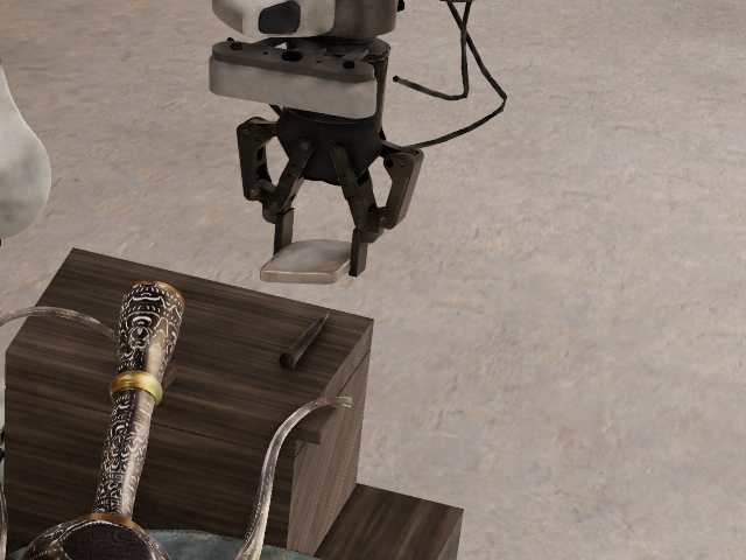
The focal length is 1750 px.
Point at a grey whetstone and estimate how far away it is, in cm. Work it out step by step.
Location: (294, 266)
Opposite edges: (267, 261), (350, 261)
Size in pixels = 350 - 267 = 83 px
Actual size: about 6.3 cm
Depth = focal length * actual size / size in pixels = 1750 * 6.3 / 83 = 132.8 cm
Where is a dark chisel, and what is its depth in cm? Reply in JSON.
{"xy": [286, 362], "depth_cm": 134.0}
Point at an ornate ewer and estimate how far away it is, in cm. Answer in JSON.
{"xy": [136, 344], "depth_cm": 125.2}
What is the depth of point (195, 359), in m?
1.340
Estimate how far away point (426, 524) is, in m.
1.463
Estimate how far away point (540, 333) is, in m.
2.182
